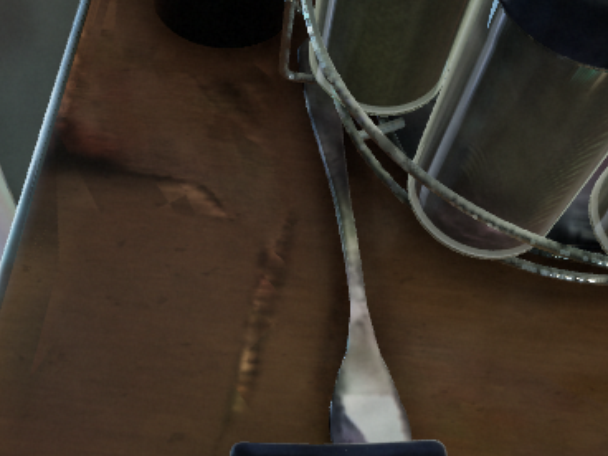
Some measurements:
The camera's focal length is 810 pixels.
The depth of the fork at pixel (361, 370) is 8 in.
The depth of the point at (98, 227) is 9 in.
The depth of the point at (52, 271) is 9 in.
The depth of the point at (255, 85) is 11 in.
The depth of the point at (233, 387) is 9 in.
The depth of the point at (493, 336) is 9 in.
